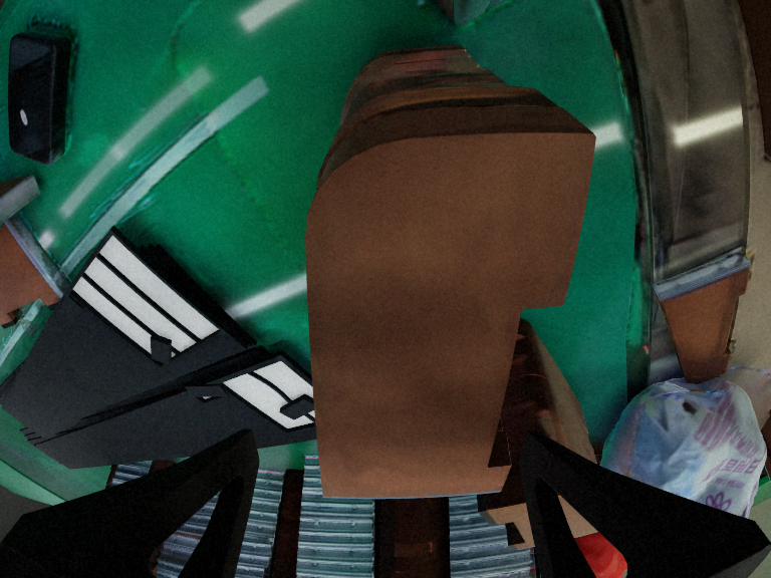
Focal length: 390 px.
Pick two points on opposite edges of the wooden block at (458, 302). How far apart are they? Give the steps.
Real size ≈ 5.2 cm
Edges: (307, 302), (565, 302)
Size in pixels = 565 − 307 = 258 px
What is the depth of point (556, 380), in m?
0.251
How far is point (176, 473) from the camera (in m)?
0.071
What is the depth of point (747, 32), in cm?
10.8
